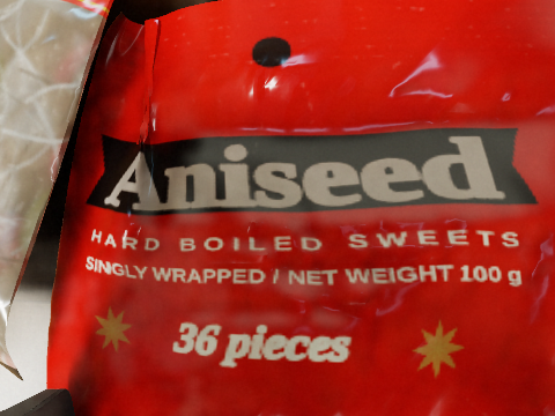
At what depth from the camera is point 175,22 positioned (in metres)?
0.091

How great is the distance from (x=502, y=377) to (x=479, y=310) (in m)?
0.011

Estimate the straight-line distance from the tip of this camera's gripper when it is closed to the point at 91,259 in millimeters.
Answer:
48

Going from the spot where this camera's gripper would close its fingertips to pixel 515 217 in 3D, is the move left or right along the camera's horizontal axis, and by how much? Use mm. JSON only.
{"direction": "right", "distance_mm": 34}

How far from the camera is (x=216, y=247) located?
84 millimetres

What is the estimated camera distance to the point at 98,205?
95 mm

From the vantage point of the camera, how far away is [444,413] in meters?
0.079

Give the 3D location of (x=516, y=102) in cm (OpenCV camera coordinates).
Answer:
(4.1, -1.8, 8.9)

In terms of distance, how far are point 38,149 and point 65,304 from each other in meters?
0.033

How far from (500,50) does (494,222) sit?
0.101 feet

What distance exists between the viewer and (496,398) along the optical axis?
3.11 inches

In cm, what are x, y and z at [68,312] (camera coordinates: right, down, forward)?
(-4.1, 2.1, 9.7)

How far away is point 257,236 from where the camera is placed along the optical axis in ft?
0.274

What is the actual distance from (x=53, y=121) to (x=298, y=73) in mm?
43

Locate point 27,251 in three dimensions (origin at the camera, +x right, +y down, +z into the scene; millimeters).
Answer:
(-42, 7, 82)

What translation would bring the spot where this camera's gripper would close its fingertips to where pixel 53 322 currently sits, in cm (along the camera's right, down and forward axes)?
(-4.8, -1.5, 0.7)

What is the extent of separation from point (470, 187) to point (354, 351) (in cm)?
3.2

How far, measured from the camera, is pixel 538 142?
0.088 meters

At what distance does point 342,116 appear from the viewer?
90 mm

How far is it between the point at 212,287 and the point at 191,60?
41mm

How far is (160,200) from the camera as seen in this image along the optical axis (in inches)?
3.60
